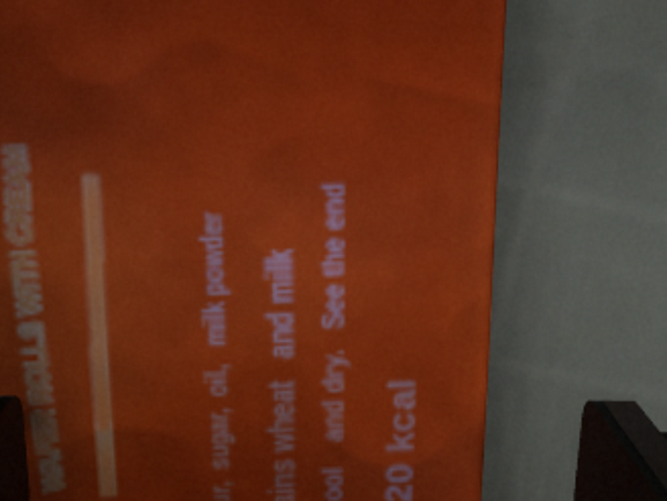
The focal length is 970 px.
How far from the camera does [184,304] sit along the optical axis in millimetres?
154

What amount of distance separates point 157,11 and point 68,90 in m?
0.018

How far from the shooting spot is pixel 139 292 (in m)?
0.154

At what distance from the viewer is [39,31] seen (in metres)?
0.145

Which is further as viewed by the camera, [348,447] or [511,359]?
[511,359]

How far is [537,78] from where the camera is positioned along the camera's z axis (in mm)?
197

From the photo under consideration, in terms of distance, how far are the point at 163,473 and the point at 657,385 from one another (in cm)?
11.3

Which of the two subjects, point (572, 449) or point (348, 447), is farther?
point (572, 449)

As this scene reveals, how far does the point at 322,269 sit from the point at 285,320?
10mm

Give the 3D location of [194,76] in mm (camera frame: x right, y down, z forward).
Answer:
(-21, -26, 147)

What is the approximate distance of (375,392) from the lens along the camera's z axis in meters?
0.159

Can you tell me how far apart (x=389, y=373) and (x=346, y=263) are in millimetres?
20

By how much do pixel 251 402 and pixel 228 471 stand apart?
13 mm

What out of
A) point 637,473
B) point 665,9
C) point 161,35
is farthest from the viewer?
point 665,9

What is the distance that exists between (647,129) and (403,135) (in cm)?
7.4

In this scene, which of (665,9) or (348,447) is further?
(665,9)

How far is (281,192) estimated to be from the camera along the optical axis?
151 mm

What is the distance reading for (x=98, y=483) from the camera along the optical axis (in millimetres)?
160

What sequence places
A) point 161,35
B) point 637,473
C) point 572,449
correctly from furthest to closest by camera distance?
point 572,449, point 161,35, point 637,473

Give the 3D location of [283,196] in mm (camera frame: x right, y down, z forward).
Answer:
(-8, -8, 152)

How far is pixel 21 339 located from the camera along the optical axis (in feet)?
0.504

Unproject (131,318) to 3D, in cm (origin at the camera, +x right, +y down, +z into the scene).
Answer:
(-3.2, 1.1, 15.4)

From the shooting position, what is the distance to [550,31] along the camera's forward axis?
19.5 centimetres
